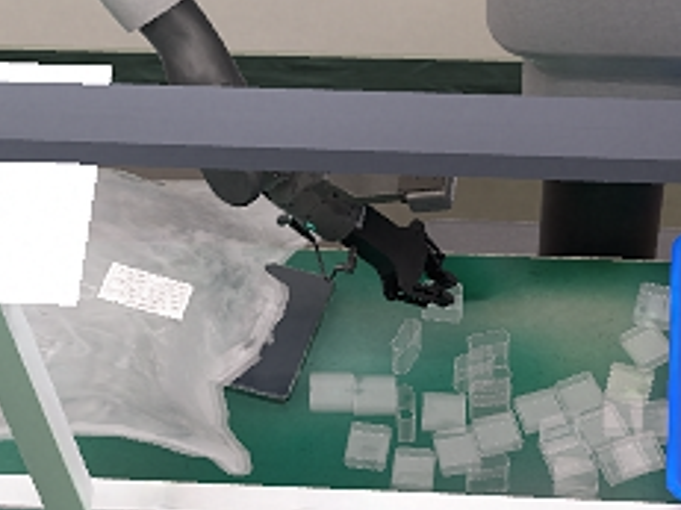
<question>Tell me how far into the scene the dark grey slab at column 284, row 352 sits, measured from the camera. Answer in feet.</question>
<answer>It's roughly 9.0 feet from the lens.</answer>
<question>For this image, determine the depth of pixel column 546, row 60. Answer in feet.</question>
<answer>Roughly 8.4 feet from the viewpoint.</answer>
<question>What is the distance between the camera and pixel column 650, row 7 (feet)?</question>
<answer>Roughly 8.2 feet.</answer>
